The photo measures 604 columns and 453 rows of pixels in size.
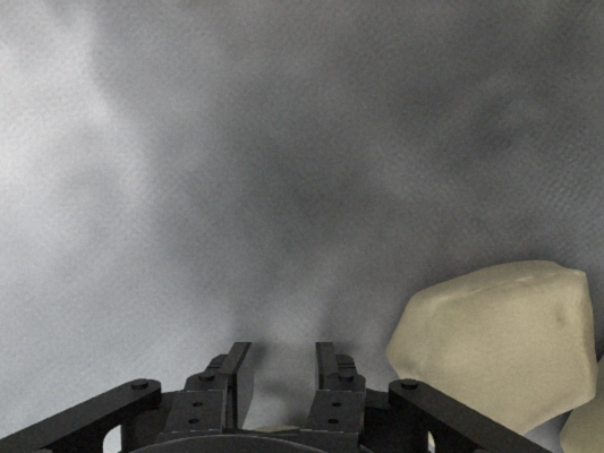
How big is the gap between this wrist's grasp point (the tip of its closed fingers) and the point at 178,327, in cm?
4.7

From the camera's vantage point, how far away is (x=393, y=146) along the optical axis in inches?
7.82

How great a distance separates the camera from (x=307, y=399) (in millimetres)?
205

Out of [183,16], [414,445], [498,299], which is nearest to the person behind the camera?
[414,445]

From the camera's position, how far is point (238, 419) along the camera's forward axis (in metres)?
0.163

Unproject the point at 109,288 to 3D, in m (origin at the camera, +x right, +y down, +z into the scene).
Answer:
(-0.077, 0.025, 0.203)

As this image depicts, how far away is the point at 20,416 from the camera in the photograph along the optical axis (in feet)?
0.677

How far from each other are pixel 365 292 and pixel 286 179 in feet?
0.181

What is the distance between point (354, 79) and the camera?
0.197 meters

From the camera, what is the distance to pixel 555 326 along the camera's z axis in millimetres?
172

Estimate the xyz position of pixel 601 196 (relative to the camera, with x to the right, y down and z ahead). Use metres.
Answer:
(0.119, -0.012, 0.199)

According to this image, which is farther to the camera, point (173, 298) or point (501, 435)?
point (173, 298)

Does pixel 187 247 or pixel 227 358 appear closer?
pixel 227 358

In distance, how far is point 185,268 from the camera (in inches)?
7.96

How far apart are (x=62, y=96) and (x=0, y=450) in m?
0.134

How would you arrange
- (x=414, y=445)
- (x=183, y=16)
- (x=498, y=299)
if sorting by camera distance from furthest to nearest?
(x=183, y=16) → (x=498, y=299) → (x=414, y=445)

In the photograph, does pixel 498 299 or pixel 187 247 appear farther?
pixel 187 247

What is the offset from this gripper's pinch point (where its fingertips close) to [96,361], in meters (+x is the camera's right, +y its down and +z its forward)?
(-0.075, -0.001, 0.014)

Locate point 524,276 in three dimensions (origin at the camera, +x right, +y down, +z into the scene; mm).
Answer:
(78, 18, 175)

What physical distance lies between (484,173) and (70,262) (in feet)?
0.550

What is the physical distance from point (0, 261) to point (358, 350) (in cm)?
14.7

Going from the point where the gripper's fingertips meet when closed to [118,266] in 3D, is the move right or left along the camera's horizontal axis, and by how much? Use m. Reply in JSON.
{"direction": "left", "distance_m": 0.066}

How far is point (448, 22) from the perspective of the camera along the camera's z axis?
0.195m

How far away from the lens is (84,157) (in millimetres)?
200

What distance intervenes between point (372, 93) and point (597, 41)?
0.297 feet

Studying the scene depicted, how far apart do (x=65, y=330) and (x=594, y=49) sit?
237mm
